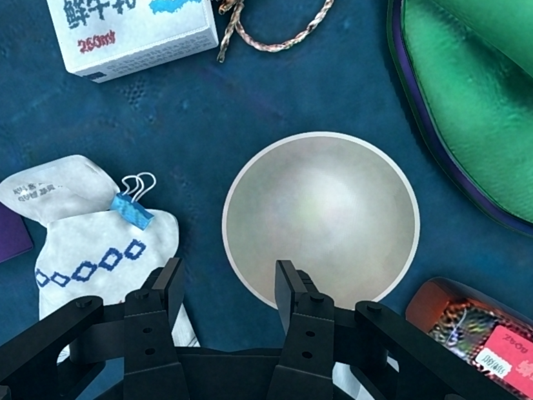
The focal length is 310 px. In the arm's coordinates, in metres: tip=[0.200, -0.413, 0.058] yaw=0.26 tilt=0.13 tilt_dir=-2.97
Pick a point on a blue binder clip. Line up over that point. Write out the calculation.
Blue binder clip: at (131, 215)
Spot straight below the gripper: (243, 239)
Gap right in the image ~ -0.082 m
Gap up in the image ~ 0.016 m
Image right, in the arm's axes = (cos(yaw), sin(yaw)) = (cos(0.26), sin(0.26)) = (0.966, 0.257)
Image up, in the arm's axes = (-sin(yaw), cos(yaw)) = (-0.257, 0.966)
Move = gap right * image right + gap up * image up = -0.082 * (0.966, 0.257) + 0.016 * (-0.257, 0.966) = (-0.083, -0.006) m
Goal = tip + move = (0.200, -0.413) + (-0.083, -0.006) = (0.117, -0.419) m
Length of the move = sqrt((-0.083)**2 + (-0.006)**2) = 0.083 m
Already lined up (within 0.02 m)? 0.083 >= 0.02, so no
